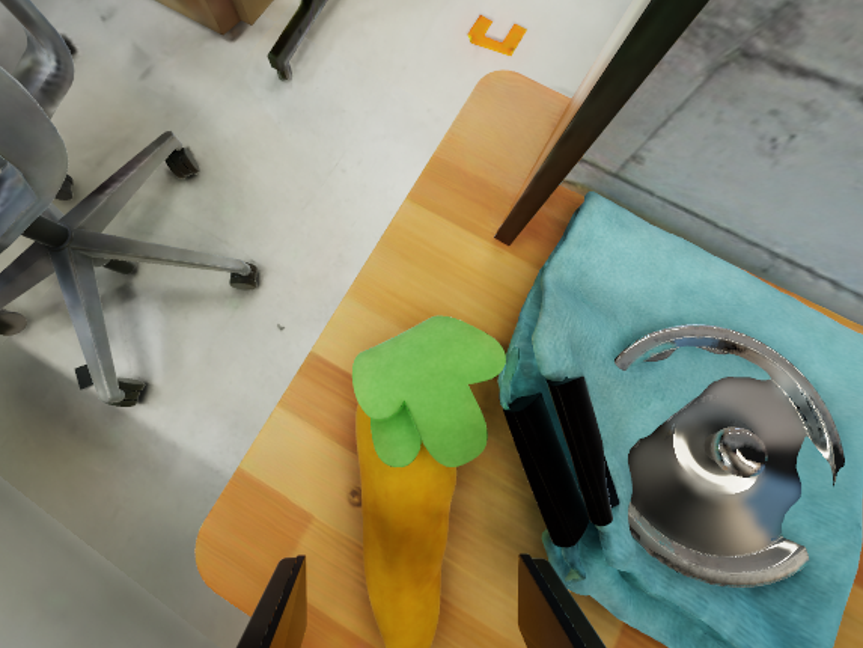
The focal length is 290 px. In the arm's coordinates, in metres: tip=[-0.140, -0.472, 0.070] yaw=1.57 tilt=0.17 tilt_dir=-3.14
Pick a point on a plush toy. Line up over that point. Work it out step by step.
Plush toy: at (426, 421)
Spot straight below the gripper: (409, 548)
Offset right in the picture: about 0.005 m
Offset up in the picture: about 0.044 m
Picture right, in the arm's axes = (cos(yaw), sin(yaw)) = (cos(1.57), sin(1.57)) = (0.001, 1.000)
Picture up, in the arm's axes = (-sin(yaw), cos(yaw)) = (-1.000, 0.001)
Move = offset right * picture right + offset up * picture up = 0.005 * (0.001, 1.000) + 0.044 * (-1.000, 0.001) = (-0.044, 0.005) m
New position = tip + move = (-0.140, -0.472) + (-0.044, 0.005) = (-0.184, -0.467) m
Length of the move = sqrt((-0.044)^2 + 0.005^2) = 0.044 m
Already lined up (within 0.02 m)? 0.044 >= 0.02, so no
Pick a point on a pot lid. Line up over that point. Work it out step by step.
Pot lid: at (750, 427)
Spot straight below the gripper: (409, 548)
Offset right in the picture: about 0.136 m
Offset up in the picture: about 0.039 m
Picture right, in the arm's axes = (cos(yaw), sin(yaw)) = (cos(1.57), sin(1.57)) = (0.001, 1.000)
Picture up, in the arm's axes = (-sin(yaw), cos(yaw)) = (-1.000, 0.001)
Move = offset right * picture right + offset up * picture up = 0.136 * (0.001, 1.000) + 0.039 * (-1.000, 0.001) = (-0.039, 0.136) m
New position = tip + move = (-0.140, -0.472) + (-0.039, 0.136) = (-0.179, -0.336) m
Length of the move = sqrt((-0.039)^2 + 0.136^2) = 0.141 m
Already lined up (within 0.02 m)? 0.141 >= 0.02, so no
